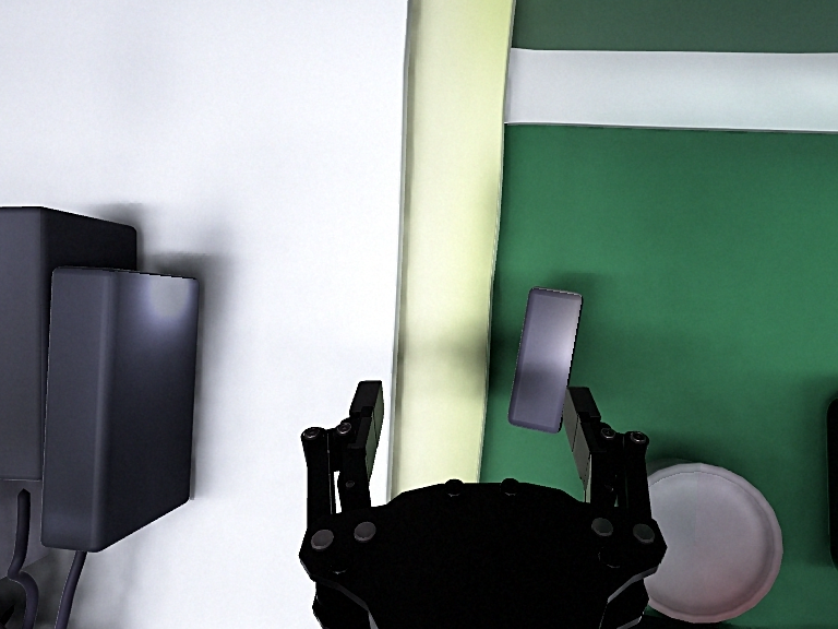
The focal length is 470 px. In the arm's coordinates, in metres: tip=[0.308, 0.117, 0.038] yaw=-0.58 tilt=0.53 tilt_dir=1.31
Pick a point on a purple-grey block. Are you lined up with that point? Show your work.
Purple-grey block: pixel (539, 329)
Spot straight below the gripper: (497, 363)
Gap right in the picture ~ 0.025 m
Gap up in the picture ~ 0.025 m
Picture right, in the arm's axes = (cos(yaw), sin(yaw)) = (cos(-0.58), sin(-0.58)) = (0.836, -0.548)
Picture up, in the arm's axes = (-sin(yaw), cos(yaw)) = (0.548, 0.836)
Move = gap right * picture right + gap up * picture up = 0.025 * (0.836, -0.548) + 0.025 * (0.548, 0.836) = (0.035, 0.007) m
Target = tip + move = (0.308, 0.117) + (0.035, 0.007) = (0.343, 0.124) m
Length of the move = sqrt(0.035**2 + 0.007**2) = 0.036 m
Lined up (within 0.02 m)? 0.036 >= 0.02, so no
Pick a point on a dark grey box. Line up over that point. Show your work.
Dark grey box: pixel (107, 349)
Spot straight below the gripper: (497, 363)
Gap right in the picture ~ -0.179 m
Gap up in the picture ~ 0.008 m
Picture right, in the arm's axes = (cos(yaw), sin(yaw)) = (cos(-0.58), sin(-0.58)) = (0.836, -0.548)
Picture up, in the arm's axes = (-sin(yaw), cos(yaw)) = (0.548, 0.836)
Move = gap right * picture right + gap up * picture up = -0.179 * (0.836, -0.548) + 0.008 * (0.548, 0.836) = (-0.145, 0.105) m
Target = tip + move = (0.308, 0.117) + (-0.145, 0.105) = (0.163, 0.222) m
Length of the move = sqrt((-0.145)**2 + 0.105**2) = 0.179 m
Lined up before the move (within 0.02 m)? 0.179 >= 0.02, so no
